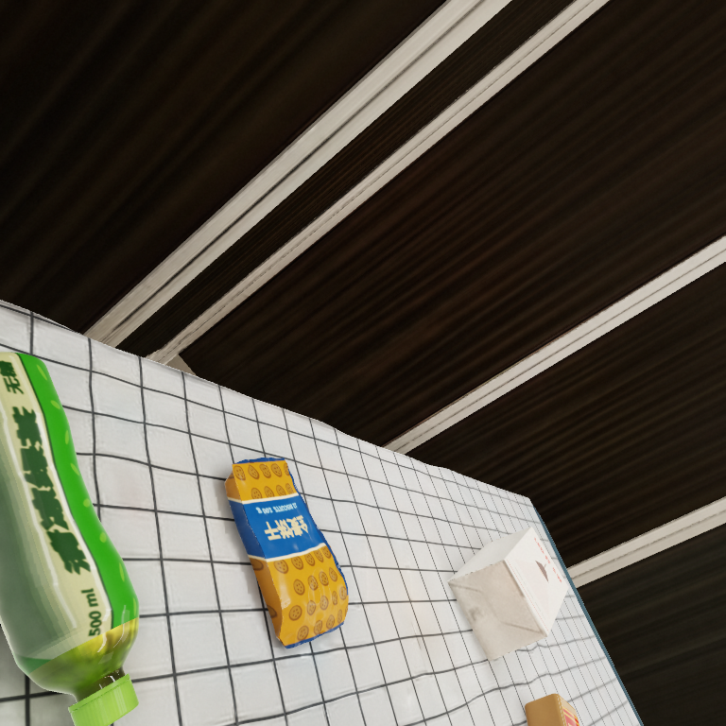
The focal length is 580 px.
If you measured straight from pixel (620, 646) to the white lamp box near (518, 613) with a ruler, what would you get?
92.9 centimeters

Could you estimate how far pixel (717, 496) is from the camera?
129.7 centimeters

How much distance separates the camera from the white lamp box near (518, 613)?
71.3 centimeters

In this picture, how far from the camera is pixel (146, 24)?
57.5 centimeters

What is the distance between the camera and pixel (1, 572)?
29.6 centimeters

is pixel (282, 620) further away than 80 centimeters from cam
no

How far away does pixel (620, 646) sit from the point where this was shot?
143.1 centimeters

